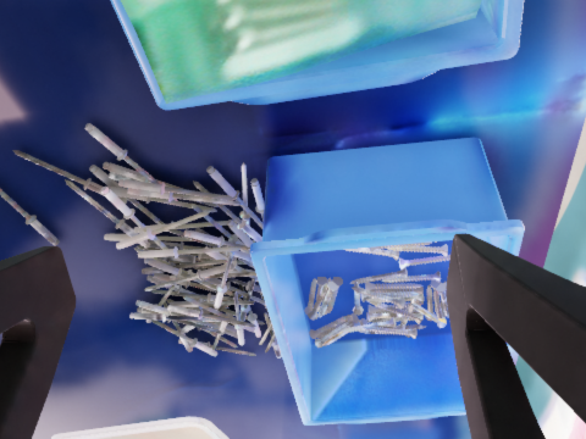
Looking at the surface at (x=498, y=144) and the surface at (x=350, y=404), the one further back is the surface at (x=350, y=404).
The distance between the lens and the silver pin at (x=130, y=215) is 23.7 cm.
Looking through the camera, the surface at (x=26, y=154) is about 22.5 cm away.
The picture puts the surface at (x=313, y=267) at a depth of 27.3 cm.
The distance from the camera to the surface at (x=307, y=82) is 14.1 cm.
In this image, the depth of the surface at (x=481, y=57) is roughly 13.4 cm.
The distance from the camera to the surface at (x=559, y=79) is 19.6 cm.
